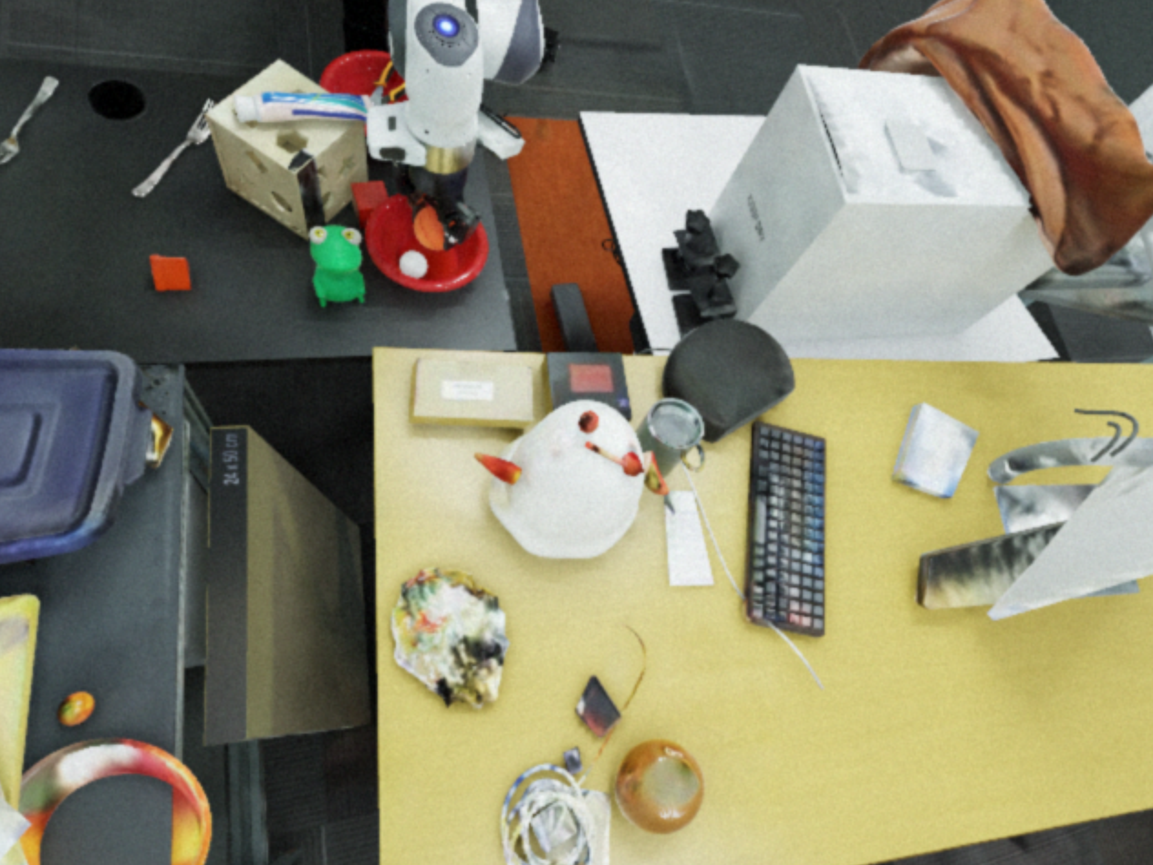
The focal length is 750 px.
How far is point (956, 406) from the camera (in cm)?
133.8
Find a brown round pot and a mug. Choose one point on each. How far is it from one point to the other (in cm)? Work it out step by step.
Brown round pot: pixel (668, 802), depth ≈ 87.6 cm
Mug: pixel (668, 427), depth ≈ 101.1 cm
Difference in the image plane ≈ 44.8 cm
Depth difference = 101.1 - 87.6 = 13.5 cm
Total distance = √(difference in the image plane² + depth difference²) = √(44.8² + 13.5²) = 46.8 cm
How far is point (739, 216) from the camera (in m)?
1.272
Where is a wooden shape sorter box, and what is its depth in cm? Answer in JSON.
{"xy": [314, 190], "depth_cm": 104.5}
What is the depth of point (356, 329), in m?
1.082
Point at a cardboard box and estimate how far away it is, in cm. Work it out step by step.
Pixel: (312, 590)
Edges: (287, 461), (287, 734)
Apparent size = 734 - 461 = 273 px
Physical size ≈ 42.5 cm
Depth = focal length × physical size / apparent size = 750 × 42.5 / 273 = 116.8 cm
